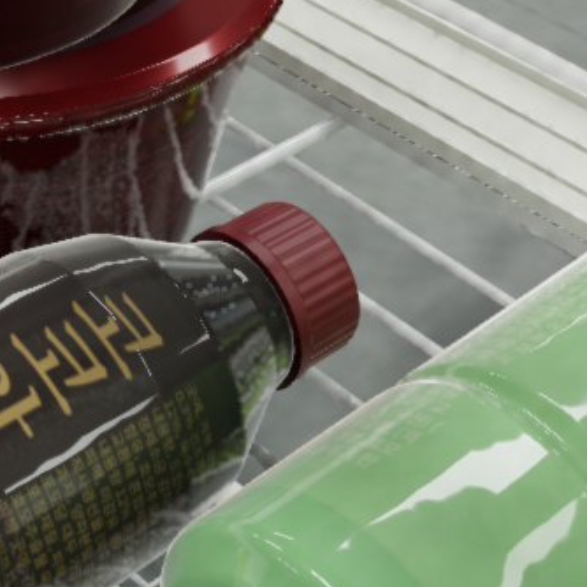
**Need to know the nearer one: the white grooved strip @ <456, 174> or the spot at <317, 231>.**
the spot at <317, 231>

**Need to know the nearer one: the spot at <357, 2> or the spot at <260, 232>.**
the spot at <260, 232>

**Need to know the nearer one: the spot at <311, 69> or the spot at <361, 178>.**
the spot at <311, 69>

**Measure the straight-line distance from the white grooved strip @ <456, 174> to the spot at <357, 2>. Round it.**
8 centimetres

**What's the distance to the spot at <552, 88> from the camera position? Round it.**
38 centimetres

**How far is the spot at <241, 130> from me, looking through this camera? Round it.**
38 centimetres

